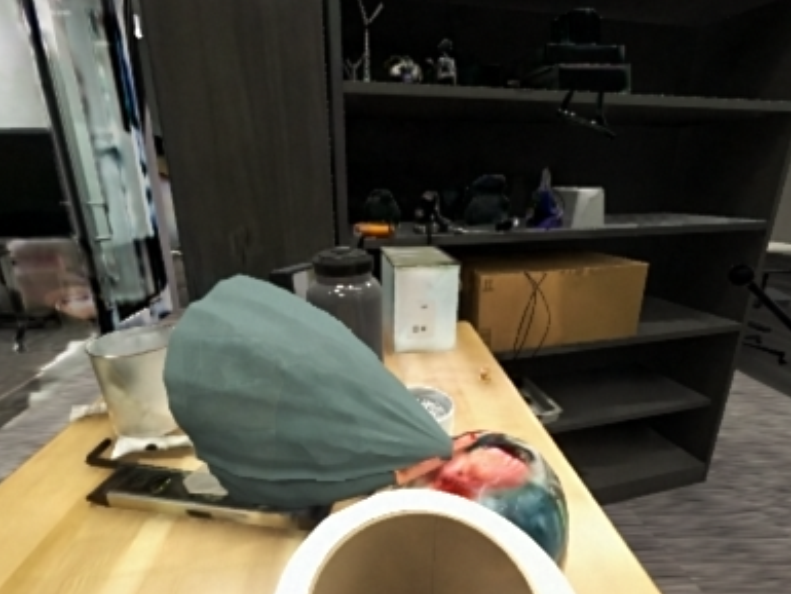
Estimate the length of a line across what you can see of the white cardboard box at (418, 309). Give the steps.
Physical size ~ 15.1 cm
Opposite edges: (416, 353), (420, 267)
Size in the image = sqrt((420 - 416)**2 + (353 - 267)**2) = 86 px
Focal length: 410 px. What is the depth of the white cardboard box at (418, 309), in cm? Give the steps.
Depth = focal length * physical size / size in the image = 410 * 15.1 / 86 = 72.0 cm
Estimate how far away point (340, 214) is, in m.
1.066
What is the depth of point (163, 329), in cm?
52.6
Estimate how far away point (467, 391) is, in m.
0.591
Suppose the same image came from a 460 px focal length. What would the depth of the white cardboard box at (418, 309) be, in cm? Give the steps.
Depth = focal length * physical size / size in the image = 460 * 15.1 / 86 = 80.8 cm
